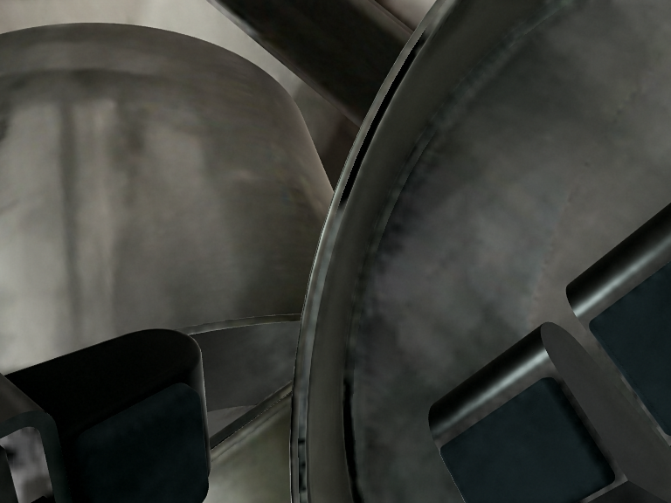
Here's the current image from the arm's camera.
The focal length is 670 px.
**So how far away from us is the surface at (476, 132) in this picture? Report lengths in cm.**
Approximately 16.3cm.

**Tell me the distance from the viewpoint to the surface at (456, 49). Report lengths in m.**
Approximately 0.136m.

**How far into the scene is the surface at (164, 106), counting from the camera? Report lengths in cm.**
Approximately 23.5cm.

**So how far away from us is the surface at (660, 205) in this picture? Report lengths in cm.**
Approximately 15.7cm.

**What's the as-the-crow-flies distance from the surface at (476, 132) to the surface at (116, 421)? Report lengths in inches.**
Approximately 4.4in.

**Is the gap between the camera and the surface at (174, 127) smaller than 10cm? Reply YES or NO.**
NO.

